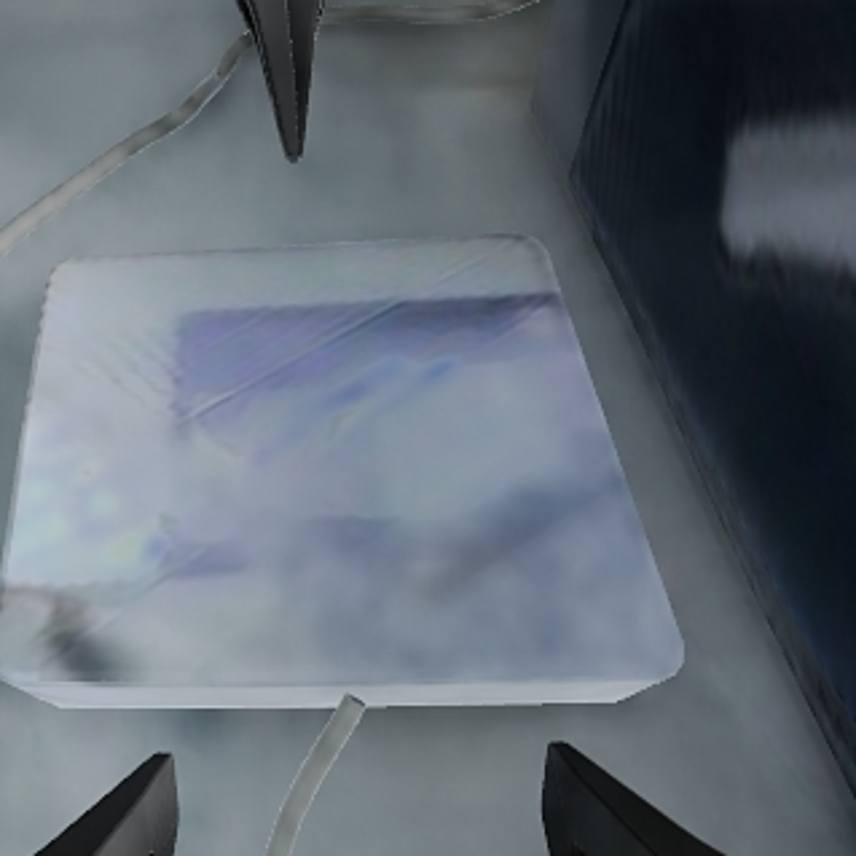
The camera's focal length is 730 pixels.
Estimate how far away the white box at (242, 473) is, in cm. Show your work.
Physical size ≈ 13.8 cm
Endpoints: (13, 478), (619, 466)
Apparent size = √((619 − 13)² + (478 − 466)²) = 606 px
Distance = focal length × physical size ÷ apparent size = 730 × 13.8 ÷ 606 = 16.6 cm
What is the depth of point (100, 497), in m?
0.16
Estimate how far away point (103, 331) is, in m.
0.18
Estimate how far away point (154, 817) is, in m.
0.10
